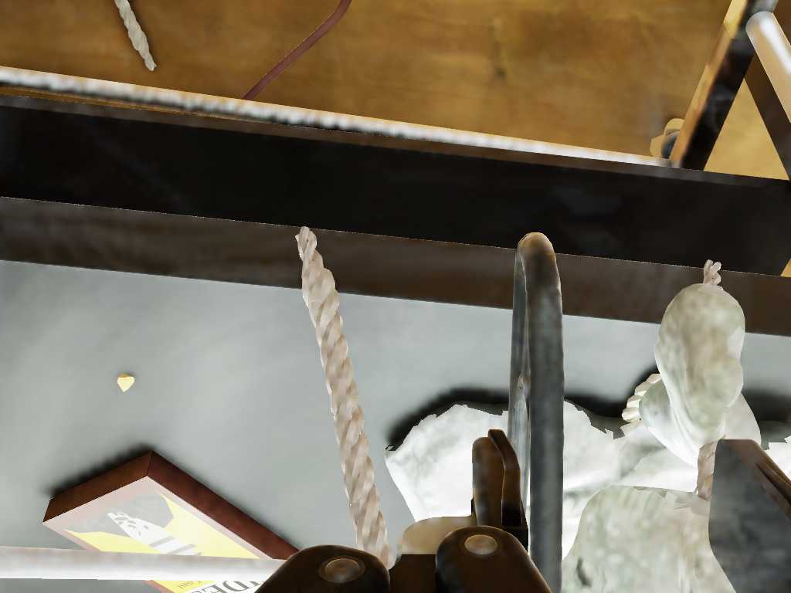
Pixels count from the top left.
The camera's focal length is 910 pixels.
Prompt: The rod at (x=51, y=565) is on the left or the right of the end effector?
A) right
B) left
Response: B

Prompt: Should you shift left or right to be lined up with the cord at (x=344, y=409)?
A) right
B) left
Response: B

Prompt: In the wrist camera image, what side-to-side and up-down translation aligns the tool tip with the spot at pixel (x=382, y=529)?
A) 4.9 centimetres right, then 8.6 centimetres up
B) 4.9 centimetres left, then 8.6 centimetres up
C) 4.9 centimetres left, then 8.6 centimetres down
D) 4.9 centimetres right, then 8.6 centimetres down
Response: C

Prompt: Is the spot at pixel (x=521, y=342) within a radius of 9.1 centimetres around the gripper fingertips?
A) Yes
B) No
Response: A

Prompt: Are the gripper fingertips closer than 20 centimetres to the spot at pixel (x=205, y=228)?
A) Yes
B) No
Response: B

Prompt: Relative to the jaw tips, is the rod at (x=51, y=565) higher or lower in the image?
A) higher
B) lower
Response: B

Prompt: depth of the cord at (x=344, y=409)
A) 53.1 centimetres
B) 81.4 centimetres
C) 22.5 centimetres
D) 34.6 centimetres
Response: D

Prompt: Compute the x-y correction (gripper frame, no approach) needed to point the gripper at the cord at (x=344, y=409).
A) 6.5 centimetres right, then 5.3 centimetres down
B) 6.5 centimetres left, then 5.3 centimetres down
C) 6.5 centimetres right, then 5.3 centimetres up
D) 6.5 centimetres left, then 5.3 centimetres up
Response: B

